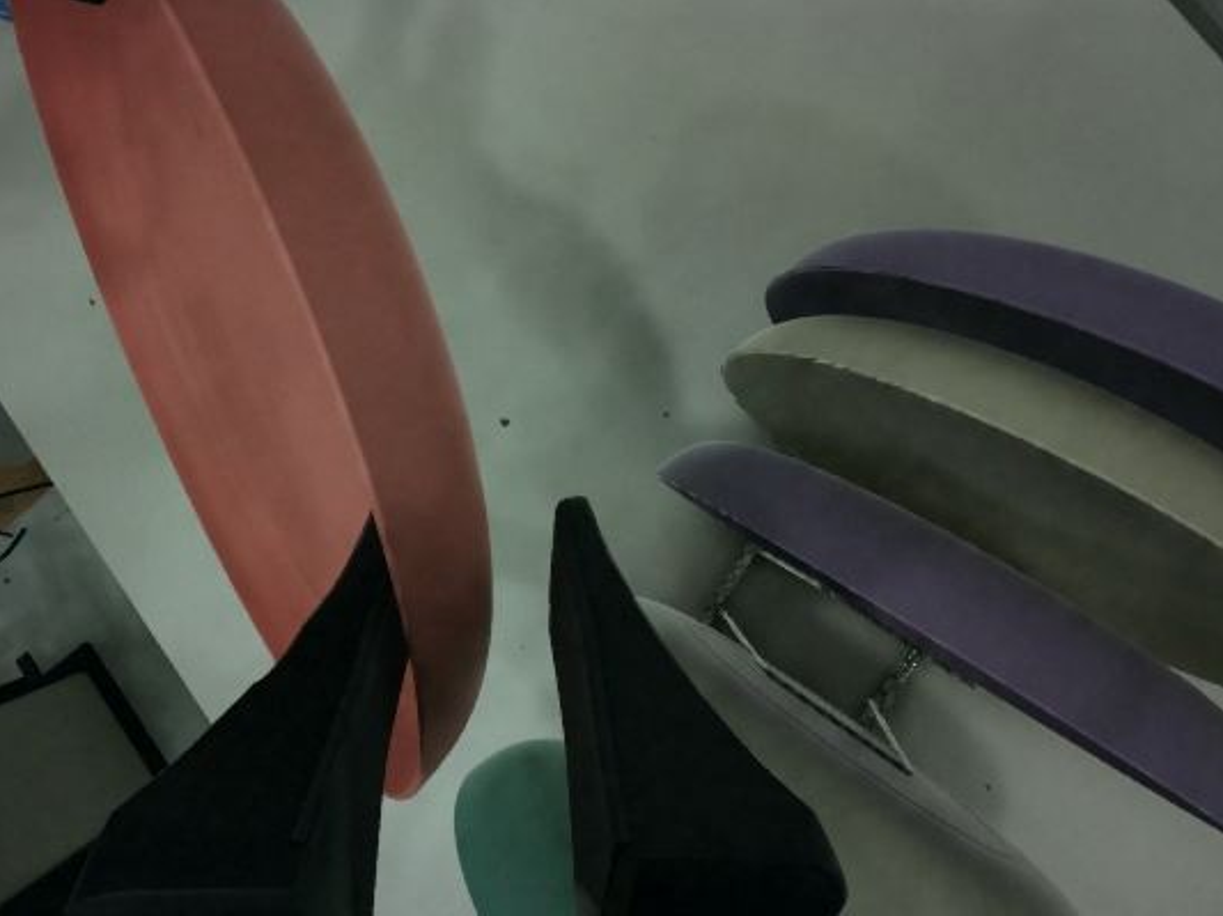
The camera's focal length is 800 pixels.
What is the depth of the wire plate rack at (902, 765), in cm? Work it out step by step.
True size ≈ 3.8 cm
Edges: (803, 702), (864, 610)
Size in pixels = √((864 − 803)² + (702 − 610)²) = 110 px
Depth = focal length × true size ÷ size in pixels = 800 × 3.8 ÷ 110 = 27.6 cm
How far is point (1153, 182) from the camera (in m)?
0.338
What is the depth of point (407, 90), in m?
0.411
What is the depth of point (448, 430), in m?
0.109
